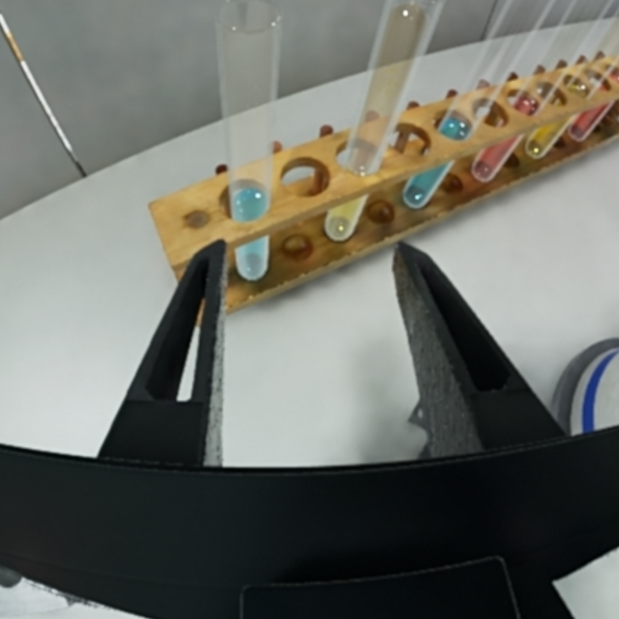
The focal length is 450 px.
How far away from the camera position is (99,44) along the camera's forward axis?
208 mm

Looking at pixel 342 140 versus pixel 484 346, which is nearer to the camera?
pixel 484 346

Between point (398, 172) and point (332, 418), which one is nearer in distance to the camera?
point (398, 172)

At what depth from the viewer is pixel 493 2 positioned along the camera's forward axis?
330 mm

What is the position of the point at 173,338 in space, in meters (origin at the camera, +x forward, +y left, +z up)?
(0.089, 0.028, -0.006)

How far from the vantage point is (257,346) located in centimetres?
25.6

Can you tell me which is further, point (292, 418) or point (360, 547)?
point (292, 418)

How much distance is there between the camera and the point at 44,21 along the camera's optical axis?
0.174 metres

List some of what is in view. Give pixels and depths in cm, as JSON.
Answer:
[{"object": "test tube", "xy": [244, 93], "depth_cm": 11.5}]

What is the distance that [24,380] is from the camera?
23.9cm

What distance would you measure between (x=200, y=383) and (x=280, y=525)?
0.035 metres

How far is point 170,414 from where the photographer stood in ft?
0.226

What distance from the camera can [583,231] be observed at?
29.6 cm

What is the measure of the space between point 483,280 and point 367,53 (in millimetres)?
211

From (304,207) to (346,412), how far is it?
11.8cm

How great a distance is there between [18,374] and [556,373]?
13.39 inches

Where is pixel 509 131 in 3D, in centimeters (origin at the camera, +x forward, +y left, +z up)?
(21.4, -11.0, 9.4)

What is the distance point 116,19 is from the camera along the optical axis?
199 mm
